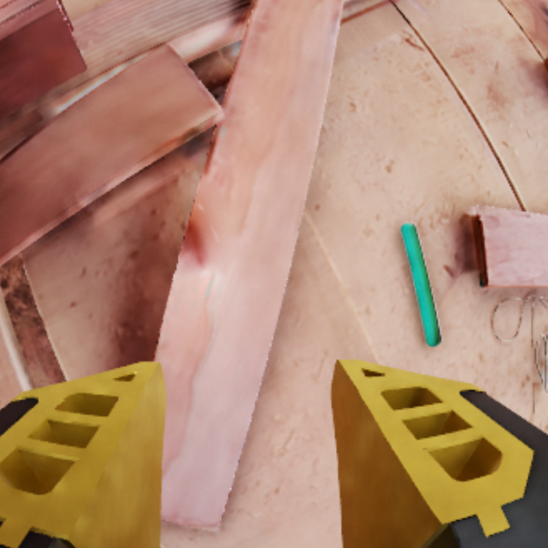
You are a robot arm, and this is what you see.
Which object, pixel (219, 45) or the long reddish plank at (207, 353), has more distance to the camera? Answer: pixel (219, 45)
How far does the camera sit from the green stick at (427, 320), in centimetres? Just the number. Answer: 25.4
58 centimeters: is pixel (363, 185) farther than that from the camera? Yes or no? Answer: no
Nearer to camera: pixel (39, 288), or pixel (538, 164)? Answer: pixel (39, 288)
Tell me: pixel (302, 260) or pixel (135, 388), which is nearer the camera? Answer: pixel (135, 388)
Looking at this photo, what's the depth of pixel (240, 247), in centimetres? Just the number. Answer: 21.3
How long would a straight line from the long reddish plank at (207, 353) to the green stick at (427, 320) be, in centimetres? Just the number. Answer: 15.2
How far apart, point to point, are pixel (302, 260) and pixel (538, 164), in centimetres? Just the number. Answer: 27.2
